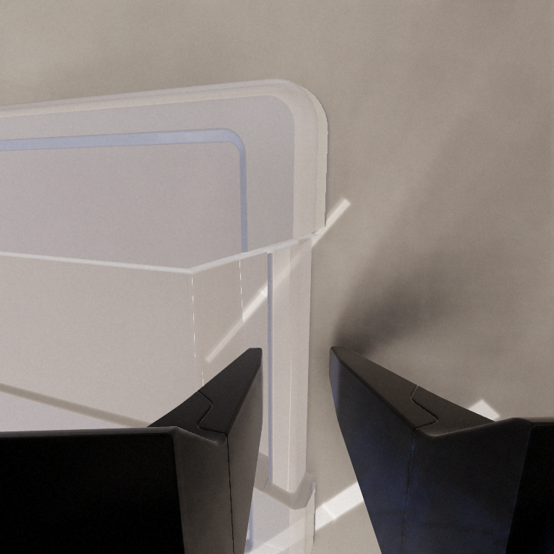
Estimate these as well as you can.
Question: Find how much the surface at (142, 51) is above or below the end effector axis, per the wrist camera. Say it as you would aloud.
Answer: Up by ninety-three millimetres.

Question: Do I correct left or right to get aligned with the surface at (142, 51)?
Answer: Left.

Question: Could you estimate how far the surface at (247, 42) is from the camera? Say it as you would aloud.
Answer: Ninety-nine millimetres.

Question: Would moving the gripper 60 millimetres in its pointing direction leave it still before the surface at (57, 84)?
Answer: No.

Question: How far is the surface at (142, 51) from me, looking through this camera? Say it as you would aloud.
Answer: One hundred ten millimetres.

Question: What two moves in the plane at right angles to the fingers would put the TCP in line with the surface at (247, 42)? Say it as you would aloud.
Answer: Left by fourteen millimetres / up by ninety-one millimetres.

